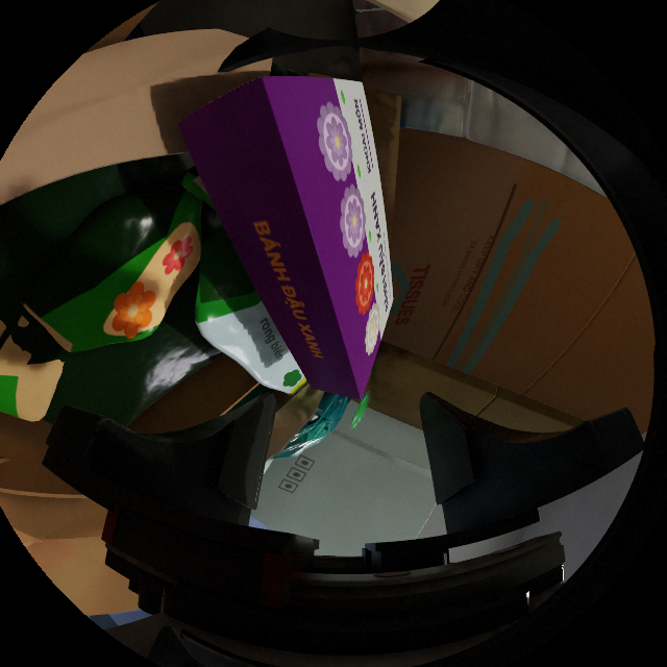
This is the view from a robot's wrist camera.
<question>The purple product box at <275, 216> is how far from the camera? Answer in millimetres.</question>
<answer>105 mm</answer>
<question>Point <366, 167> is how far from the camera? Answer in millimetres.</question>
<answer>158 mm</answer>
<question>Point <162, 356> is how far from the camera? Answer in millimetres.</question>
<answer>218 mm</answer>
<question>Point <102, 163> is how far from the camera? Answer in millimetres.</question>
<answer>62 mm</answer>
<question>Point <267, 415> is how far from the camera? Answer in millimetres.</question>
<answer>133 mm</answer>
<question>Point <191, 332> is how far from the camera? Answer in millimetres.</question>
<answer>232 mm</answer>
